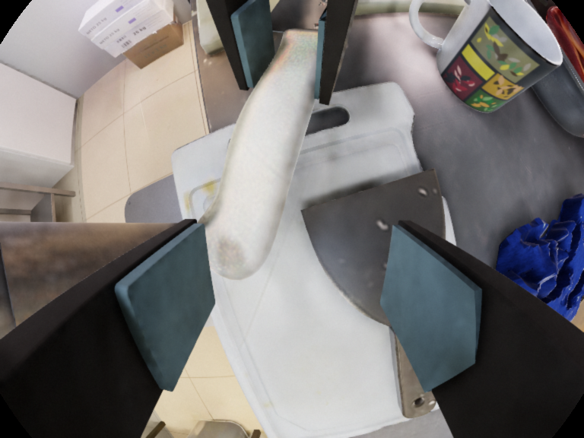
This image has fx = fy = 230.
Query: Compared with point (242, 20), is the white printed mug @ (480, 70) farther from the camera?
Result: yes
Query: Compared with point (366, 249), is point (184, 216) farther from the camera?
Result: yes
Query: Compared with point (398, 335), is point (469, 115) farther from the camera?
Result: yes
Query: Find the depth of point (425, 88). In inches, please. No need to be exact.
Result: Around 6 in.
